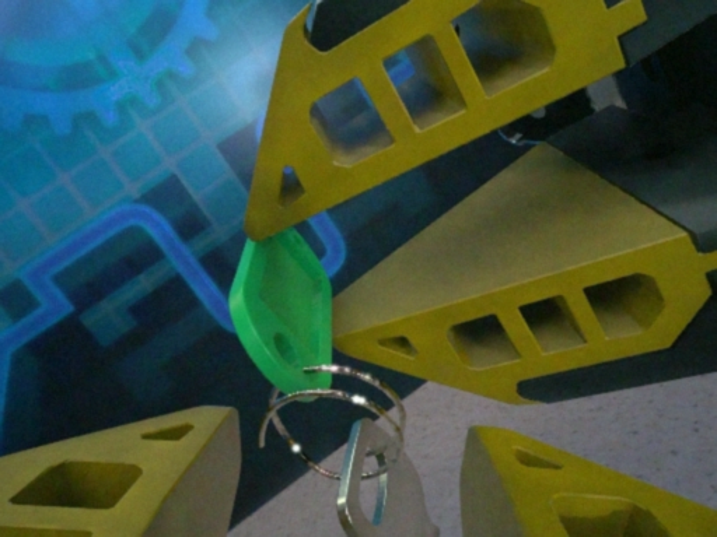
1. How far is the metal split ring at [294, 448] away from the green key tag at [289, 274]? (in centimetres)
It's about 3.2 centimetres.
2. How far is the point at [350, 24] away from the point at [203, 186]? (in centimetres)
It's about 46.0 centimetres.
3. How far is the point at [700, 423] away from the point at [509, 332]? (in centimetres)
It's about 33.5 centimetres.
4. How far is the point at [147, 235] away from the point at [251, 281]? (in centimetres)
It's about 45.2 centimetres.
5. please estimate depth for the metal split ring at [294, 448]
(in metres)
It's about 0.097 metres away.
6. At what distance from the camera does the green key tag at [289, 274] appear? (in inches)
Approximately 4.4 inches.
